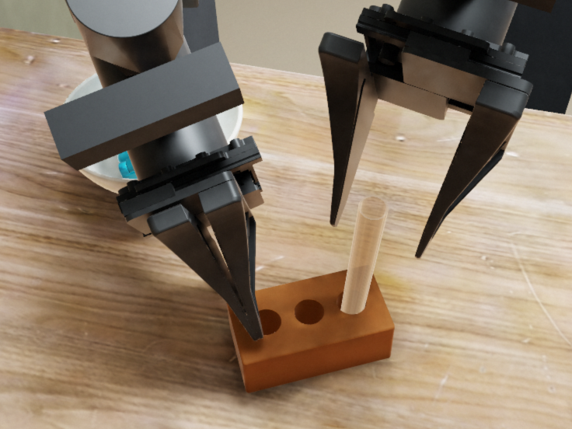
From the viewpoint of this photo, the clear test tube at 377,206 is 17.1 inches away.
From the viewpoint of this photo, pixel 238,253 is 18.0 inches away.
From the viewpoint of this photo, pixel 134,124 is 14.8 inches away.
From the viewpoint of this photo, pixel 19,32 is 30.8 inches away.
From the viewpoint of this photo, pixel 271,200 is 24.9 inches away.
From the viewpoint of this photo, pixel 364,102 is 16.3 inches away.
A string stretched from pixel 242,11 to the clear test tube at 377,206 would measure 76.0 inches.
